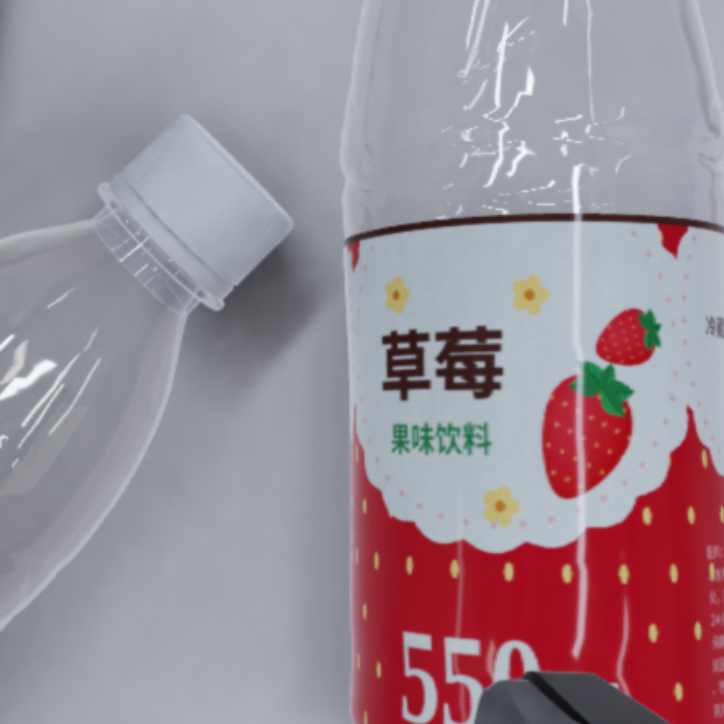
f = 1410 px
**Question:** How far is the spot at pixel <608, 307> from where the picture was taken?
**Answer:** 21.8 cm.

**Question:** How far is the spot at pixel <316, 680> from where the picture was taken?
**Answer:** 28.4 cm.

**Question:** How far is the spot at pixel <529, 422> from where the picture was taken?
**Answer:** 21.7 cm.

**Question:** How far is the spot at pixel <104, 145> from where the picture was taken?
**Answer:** 29.6 cm.

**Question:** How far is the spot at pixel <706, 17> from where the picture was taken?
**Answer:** 27.9 cm.

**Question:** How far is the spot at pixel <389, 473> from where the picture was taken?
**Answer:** 22.8 cm.

